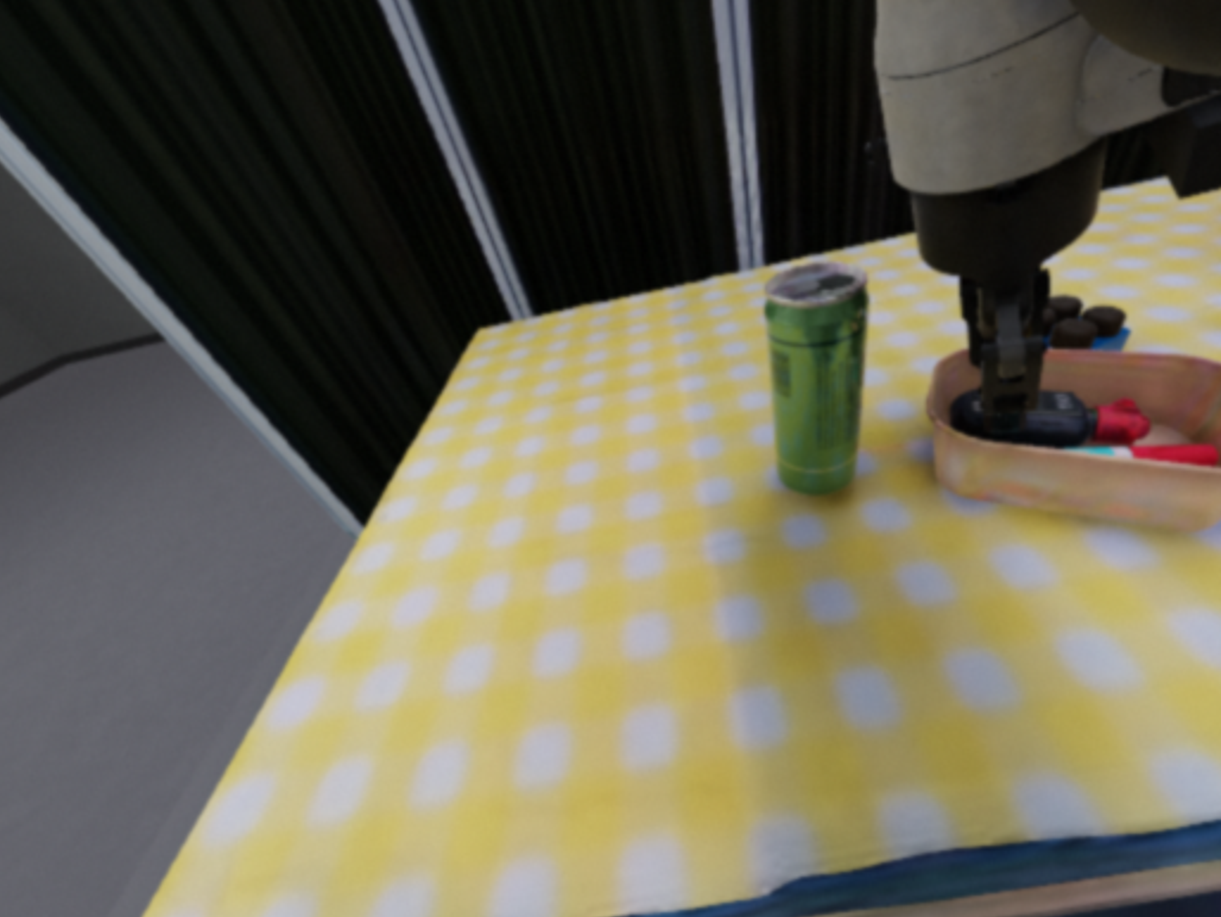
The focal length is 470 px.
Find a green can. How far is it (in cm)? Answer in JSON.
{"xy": [818, 457], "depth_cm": 30.7}
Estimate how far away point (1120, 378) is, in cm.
31.9
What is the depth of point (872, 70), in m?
0.84
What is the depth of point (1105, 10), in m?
0.10
